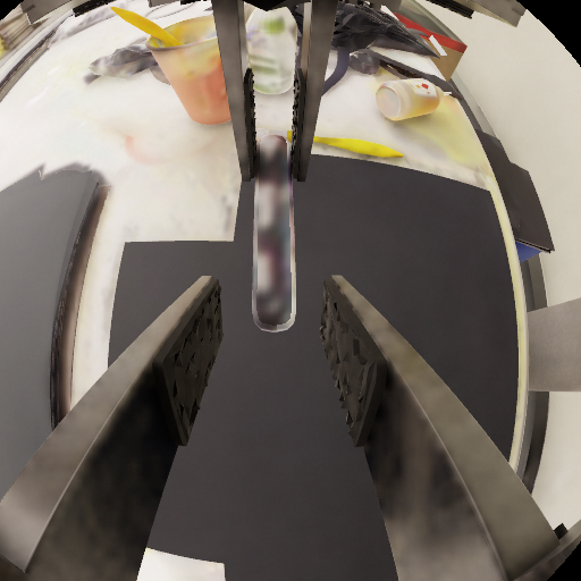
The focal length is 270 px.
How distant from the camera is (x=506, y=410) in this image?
23.8 centimetres

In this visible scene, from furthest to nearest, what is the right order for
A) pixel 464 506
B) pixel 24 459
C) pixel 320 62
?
1. pixel 24 459
2. pixel 320 62
3. pixel 464 506

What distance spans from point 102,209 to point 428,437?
37.0cm

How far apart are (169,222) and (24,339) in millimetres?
232

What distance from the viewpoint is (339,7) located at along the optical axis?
1.084 ft

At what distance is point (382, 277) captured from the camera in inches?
10.51

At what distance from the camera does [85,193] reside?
253mm

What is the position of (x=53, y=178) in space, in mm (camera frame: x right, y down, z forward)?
(-336, -170, 258)

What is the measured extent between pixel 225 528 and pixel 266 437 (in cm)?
11.7

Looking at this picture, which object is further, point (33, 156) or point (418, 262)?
point (33, 156)

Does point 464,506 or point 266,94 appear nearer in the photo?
point 464,506

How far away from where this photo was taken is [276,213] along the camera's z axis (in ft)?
0.39

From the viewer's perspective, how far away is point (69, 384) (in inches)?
8.45

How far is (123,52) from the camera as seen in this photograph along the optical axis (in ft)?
0.99

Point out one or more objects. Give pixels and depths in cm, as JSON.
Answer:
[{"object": "dark flat sheet", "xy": [0, 369], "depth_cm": 18.7}, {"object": "yellow brush", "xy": [161, 32], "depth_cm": 18.8}, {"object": "glue bottle", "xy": [402, 97], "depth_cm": 28.3}]

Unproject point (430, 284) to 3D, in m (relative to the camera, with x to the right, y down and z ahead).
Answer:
(0.154, -0.008, 0.269)

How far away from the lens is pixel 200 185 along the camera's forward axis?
0.934 feet

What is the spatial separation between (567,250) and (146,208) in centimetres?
180.9
